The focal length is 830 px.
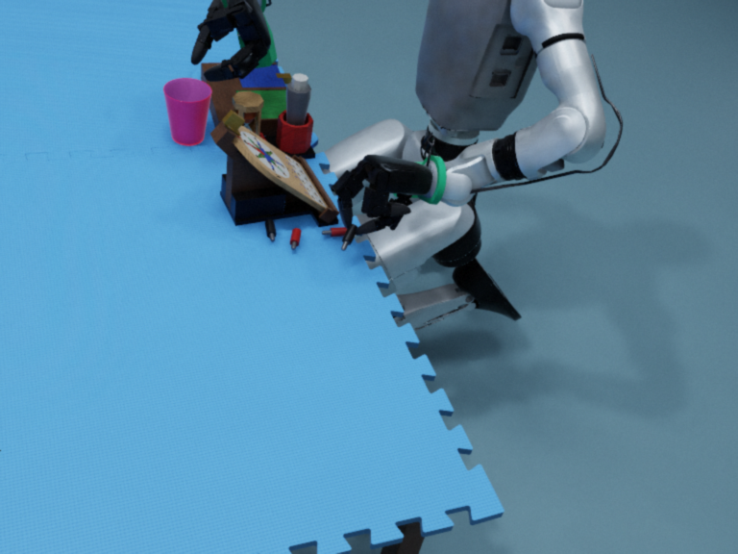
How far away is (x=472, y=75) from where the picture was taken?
3.996 ft

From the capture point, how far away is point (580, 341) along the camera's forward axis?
1.648 m

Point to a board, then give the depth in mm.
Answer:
[259, 148], 1174 mm

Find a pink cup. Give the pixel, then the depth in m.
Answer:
[192, 98], 1.324 m

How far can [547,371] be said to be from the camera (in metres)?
1.571

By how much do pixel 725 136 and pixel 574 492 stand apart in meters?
1.467

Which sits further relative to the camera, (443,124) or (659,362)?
(659,362)

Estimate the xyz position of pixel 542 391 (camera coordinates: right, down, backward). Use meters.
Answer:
(0.321, 0.212, -1.530)

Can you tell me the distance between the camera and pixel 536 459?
1.409 m

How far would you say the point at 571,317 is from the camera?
1699mm

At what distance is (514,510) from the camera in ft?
4.346

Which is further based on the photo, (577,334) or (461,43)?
(577,334)

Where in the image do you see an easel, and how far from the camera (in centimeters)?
[250,193], 118.2 centimeters

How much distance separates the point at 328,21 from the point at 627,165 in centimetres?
104.4

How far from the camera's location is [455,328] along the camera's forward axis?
1.625m

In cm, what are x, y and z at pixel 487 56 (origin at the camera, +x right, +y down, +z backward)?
(17.2, -31.9, -119.8)

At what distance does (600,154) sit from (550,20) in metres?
1.216

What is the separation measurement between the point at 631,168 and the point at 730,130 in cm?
47.2

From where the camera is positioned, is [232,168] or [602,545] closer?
[232,168]

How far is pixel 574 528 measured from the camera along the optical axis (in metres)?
1.315
